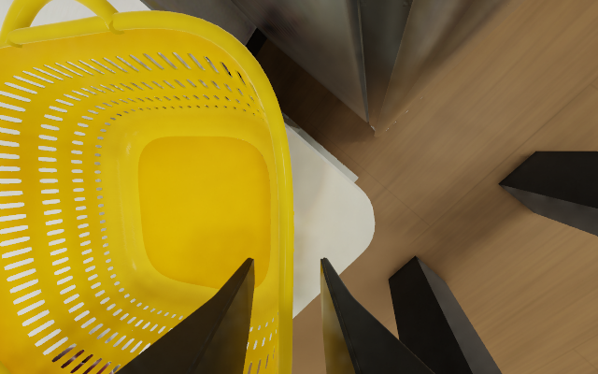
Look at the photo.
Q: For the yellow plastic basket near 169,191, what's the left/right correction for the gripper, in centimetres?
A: Seen from the wrist camera, the yellow plastic basket near 169,191 is offset from the fingertips by 9.7 centimetres left.
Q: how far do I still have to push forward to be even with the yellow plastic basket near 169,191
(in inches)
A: In the pointing direction, the distance still to close between the jaws and the yellow plastic basket near 169,191 is 3.6 inches.
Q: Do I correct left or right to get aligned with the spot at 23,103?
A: In this image, the spot at 23,103 sits on the gripper's left.
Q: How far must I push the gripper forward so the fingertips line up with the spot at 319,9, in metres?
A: To be level with the spot at 319,9, the gripper must still advance 0.096 metres.
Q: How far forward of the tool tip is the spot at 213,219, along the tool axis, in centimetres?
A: The axial distance from the jaws to the spot at 213,219 is 8.1 centimetres.
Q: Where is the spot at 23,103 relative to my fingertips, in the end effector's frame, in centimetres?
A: In the end effector's own frame, reaching the spot at 23,103 takes a move of 15.5 centimetres left, 7.8 centimetres up and 4.9 centimetres forward.
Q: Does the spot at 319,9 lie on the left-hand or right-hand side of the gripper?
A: The lateral correction needed for the spot at 319,9 is to the right.
